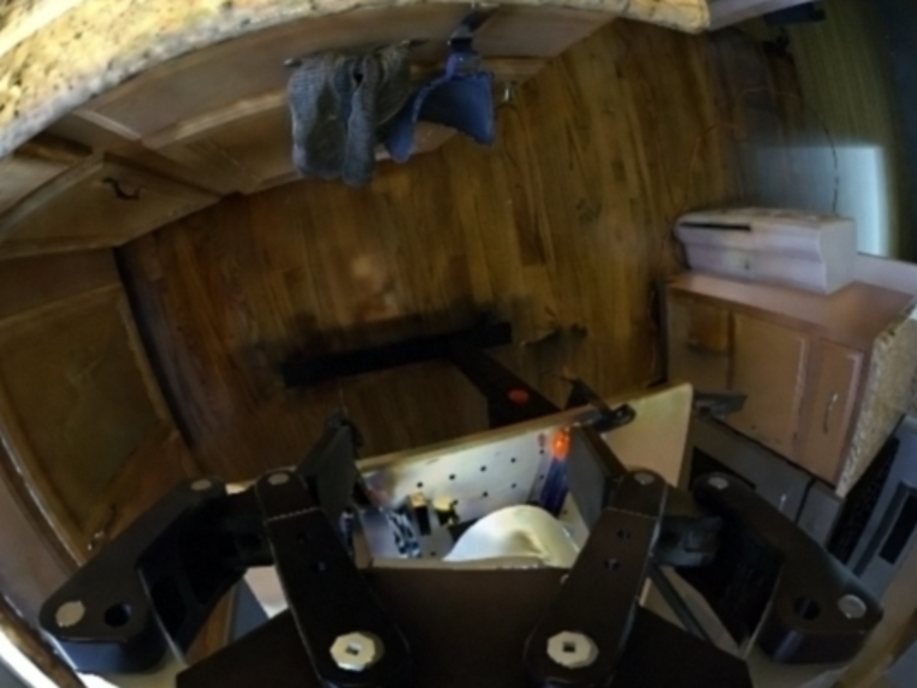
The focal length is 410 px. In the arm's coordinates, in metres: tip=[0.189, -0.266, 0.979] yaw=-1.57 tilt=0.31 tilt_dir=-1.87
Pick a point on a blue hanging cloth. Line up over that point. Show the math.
Blue hanging cloth: pixel (466, 103)
Going straight down, the gripper lands at: (348, 266)
Offset right in the image ≈ 0.117 m
Offset up in the image ≈ 0.241 m
Image right, in the arm's axes = (cos(yaw), sin(yaw)) = (cos(-1.57), sin(-1.57)) = (0.001, -1.000)
Image up, in the arm's axes = (-sin(yaw), cos(yaw)) = (1.000, 0.001)
Move = offset right × image right + offset up × image up = 0.117 × (0.001, -1.000) + 0.241 × (1.000, 0.001) = (0.241, -0.117) m
Target = tip + move = (0.189, -0.266) + (0.241, -0.117) = (0.430, -0.383) m
Length of the move = √(0.241² + (-0.117)²) = 0.268 m
Lined up to begin with (within 0.02 m)? 0.268 ≥ 0.02, so no
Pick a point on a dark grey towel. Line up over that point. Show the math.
Dark grey towel: pixel (322, 84)
Going straight down, the gripper lands at: (348, 266)
Offset right in the image ≈ -0.049 m
Offset up in the image ≈ 0.207 m
Image right, in the arm's axes = (cos(yaw), sin(yaw)) = (cos(-1.57), sin(-1.57)) = (0.001, -1.000)
Image up, in the arm's axes = (-sin(yaw), cos(yaw)) = (1.000, 0.001)
Move = offset right × image right + offset up × image up = -0.049 × (0.001, -1.000) + 0.207 × (1.000, 0.001) = (0.207, 0.049) m
Target = tip + move = (0.189, -0.266) + (0.207, 0.049) = (0.396, -0.217) m
Length of the move = √(0.207² + 0.049²) = 0.213 m
Lined up to begin with (within 0.02 m)? 0.213 ≥ 0.02, so no
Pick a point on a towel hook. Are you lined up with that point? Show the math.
Towel hook: pixel (473, 21)
Going straight down, the gripper lands at: (348, 266)
Offset right in the image ≈ 0.067 m
Offset up in the image ≈ 0.260 m
Image right, in the arm's axes = (cos(yaw), sin(yaw)) = (cos(-1.57), sin(-1.57)) = (0.001, -1.000)
Image up, in the arm's axes = (-sin(yaw), cos(yaw)) = (1.000, 0.001)
Move = offset right × image right + offset up × image up = 0.067 × (0.001, -1.000) + 0.260 × (1.000, 0.001) = (0.260, -0.067) m
Target = tip + move = (0.189, -0.266) + (0.260, -0.067) = (0.449, -0.333) m
Length of the move = √(0.260² + (-0.067)²) = 0.268 m
Lined up (within 0.02 m)? 0.268 ≥ 0.02, so no
